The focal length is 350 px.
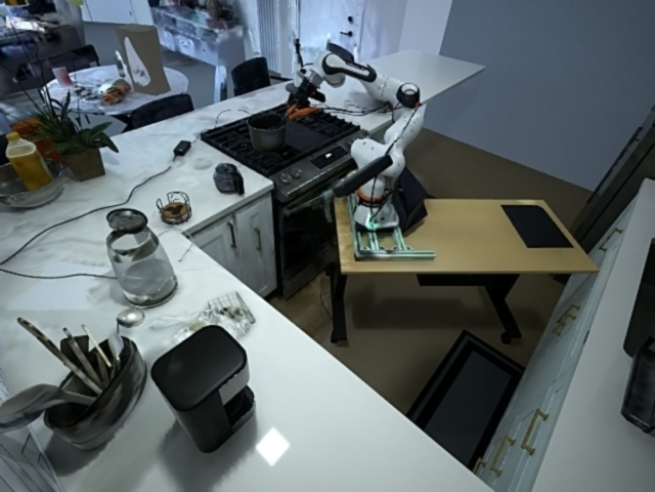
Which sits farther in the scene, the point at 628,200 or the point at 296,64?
the point at 296,64

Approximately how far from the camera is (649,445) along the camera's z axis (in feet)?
2.908

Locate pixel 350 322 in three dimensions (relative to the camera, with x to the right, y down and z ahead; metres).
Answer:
(0.145, 0.480, 2.187)

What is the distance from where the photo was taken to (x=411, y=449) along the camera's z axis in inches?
33.41

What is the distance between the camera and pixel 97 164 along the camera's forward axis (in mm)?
1556

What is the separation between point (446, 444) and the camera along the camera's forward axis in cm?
170.1

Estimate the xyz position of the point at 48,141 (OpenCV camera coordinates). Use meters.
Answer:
(-1.246, -0.464, 1.551)

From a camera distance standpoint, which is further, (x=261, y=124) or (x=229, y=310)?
(x=261, y=124)

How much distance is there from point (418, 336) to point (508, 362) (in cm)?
52.8

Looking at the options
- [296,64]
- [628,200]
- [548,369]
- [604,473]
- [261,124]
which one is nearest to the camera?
[604,473]

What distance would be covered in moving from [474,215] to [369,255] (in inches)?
27.19

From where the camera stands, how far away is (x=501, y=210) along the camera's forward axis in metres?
1.897

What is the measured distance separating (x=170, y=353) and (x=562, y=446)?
971 millimetres

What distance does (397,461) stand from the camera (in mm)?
828

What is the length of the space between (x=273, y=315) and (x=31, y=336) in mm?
697

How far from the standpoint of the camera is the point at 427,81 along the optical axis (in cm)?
281.4

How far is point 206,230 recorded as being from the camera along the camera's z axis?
4.860ft

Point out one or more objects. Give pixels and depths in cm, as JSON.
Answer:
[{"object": "griddle plate", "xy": [295, 131], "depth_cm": 198.5}, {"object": "oil bottle", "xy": [22, 152], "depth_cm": 132.7}, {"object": "kitchen utensil", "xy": [83, 361], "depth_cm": 78.7}, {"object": "large dark pot", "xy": [263, 139], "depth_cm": 164.7}, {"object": "glass electric kettle", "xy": [142, 286], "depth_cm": 103.2}]
